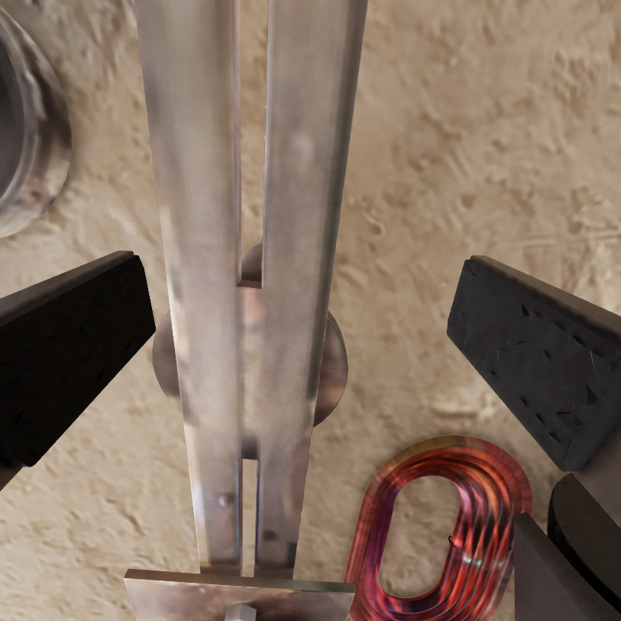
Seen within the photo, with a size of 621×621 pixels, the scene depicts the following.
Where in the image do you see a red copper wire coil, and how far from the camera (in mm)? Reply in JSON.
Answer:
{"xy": [382, 616], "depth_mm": 387}

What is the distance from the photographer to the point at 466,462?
0.335 m

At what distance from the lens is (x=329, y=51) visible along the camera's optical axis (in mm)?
86

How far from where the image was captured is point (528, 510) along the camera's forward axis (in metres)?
0.357

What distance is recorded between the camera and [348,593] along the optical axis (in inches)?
8.72

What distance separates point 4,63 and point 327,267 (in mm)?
315

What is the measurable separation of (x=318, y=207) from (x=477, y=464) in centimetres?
36.2

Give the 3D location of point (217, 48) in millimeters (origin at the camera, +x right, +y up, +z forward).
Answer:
(-30, 84, 85)

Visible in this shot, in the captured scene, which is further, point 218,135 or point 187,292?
point 187,292

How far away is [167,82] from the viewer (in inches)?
3.49

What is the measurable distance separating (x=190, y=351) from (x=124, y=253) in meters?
0.074

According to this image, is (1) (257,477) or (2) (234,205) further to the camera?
(1) (257,477)

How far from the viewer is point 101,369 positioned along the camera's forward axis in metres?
0.063

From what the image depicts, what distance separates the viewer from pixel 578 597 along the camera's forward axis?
0.243 meters

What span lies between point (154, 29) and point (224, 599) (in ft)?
1.096

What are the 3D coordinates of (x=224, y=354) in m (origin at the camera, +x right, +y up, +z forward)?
(-0.042, -0.020, 0.138)

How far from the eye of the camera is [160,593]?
22.2cm

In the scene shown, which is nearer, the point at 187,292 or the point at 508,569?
the point at 187,292
